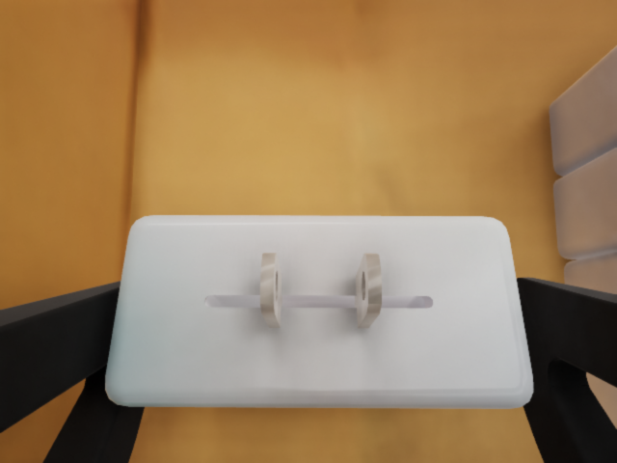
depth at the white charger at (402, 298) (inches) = 4.1
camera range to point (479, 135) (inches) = 5.0
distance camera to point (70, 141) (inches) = 3.6
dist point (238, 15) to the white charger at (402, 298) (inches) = 3.8
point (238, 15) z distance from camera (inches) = 5.3
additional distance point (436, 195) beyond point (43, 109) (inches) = 1.6
